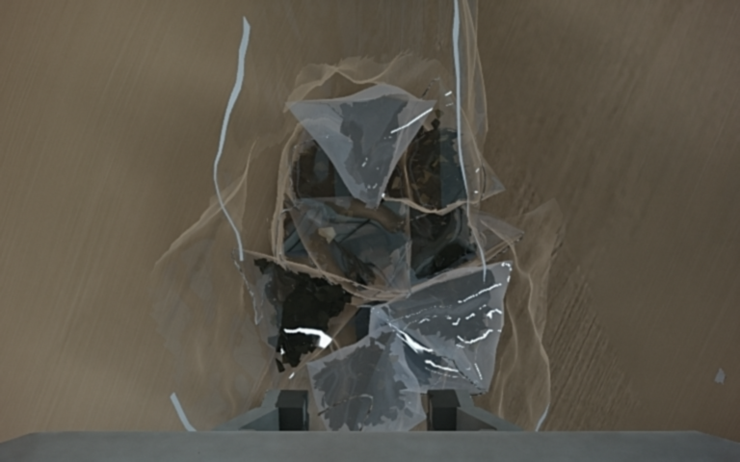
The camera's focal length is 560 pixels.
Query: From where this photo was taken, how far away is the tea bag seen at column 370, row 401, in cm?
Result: 19.4 cm
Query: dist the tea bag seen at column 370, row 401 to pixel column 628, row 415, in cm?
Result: 13.1 cm
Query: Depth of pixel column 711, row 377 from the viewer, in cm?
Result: 24.9 cm
